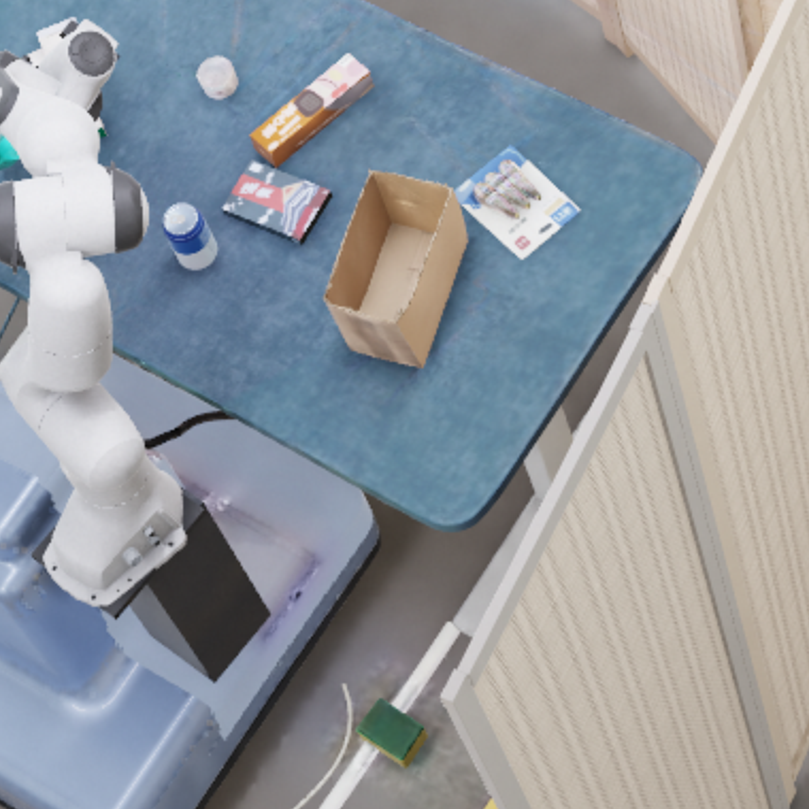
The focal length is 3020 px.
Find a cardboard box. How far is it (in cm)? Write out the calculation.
Location: (388, 271)
Edges: (365, 353), (425, 181)
Span in the image = sqrt((425 - 365)^2 + (353 - 181)^2) = 182 px
Actual span ≈ 27.0 cm
Distance = focal length * actual span / span in the image = 3020 * 27.0 / 182 = 448.0 cm
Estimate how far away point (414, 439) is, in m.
4.429
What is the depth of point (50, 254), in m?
3.937
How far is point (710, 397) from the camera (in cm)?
370.0
